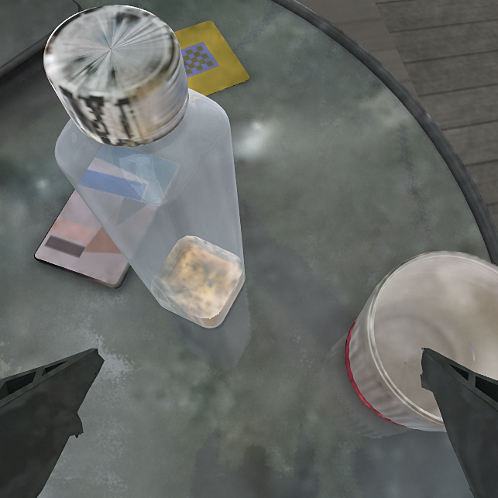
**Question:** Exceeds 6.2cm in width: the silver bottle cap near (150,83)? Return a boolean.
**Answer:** false

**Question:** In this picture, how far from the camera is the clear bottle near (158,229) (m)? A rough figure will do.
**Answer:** 0.15

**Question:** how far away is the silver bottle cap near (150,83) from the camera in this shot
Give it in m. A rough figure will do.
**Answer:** 0.11

